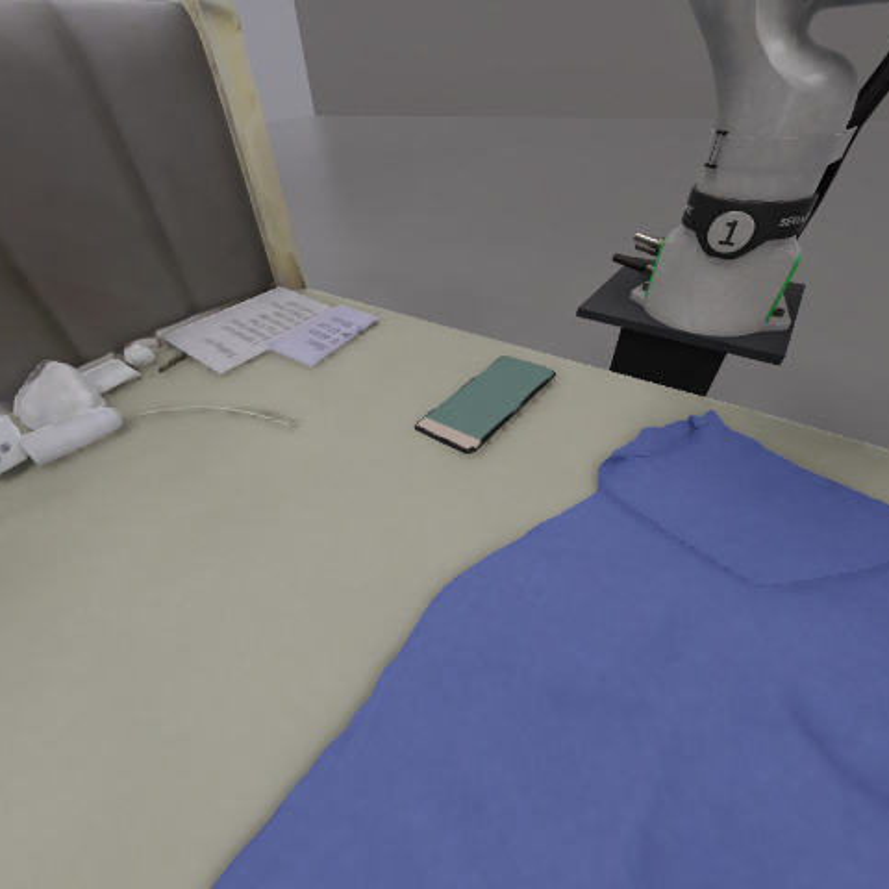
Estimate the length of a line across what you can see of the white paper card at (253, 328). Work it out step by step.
Physical size ≈ 20.4 cm
Opposite edges: (189, 355), (317, 302)
Apparent size = sqrt((317 - 189)^2 + (355 - 302)^2) = 139 px
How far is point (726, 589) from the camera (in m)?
0.28
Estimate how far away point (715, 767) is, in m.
0.22
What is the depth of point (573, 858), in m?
0.19
